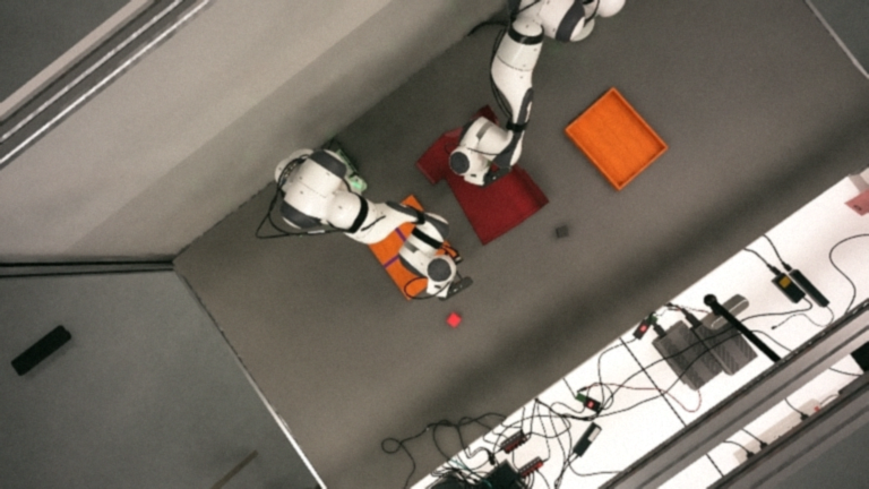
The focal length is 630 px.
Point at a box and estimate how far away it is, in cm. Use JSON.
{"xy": [613, 119], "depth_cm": 223.7}
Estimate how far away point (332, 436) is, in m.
2.296
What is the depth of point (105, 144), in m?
1.393
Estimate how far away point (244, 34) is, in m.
1.366
